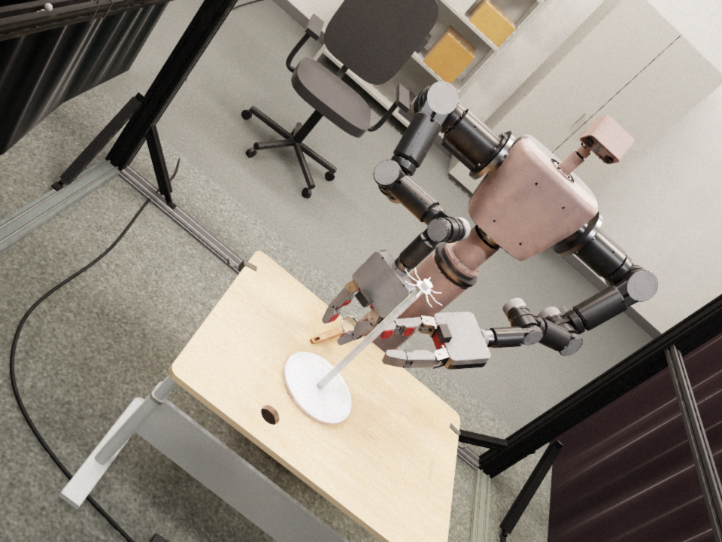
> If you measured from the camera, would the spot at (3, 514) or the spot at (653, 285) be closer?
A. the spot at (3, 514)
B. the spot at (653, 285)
A
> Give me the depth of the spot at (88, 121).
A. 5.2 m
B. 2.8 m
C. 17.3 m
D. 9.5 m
B
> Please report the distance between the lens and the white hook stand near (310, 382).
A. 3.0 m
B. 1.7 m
B
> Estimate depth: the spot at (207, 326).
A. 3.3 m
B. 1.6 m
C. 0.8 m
B
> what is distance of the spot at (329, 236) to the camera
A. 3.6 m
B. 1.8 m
A
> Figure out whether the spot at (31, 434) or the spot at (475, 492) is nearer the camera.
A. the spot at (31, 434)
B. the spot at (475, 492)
A
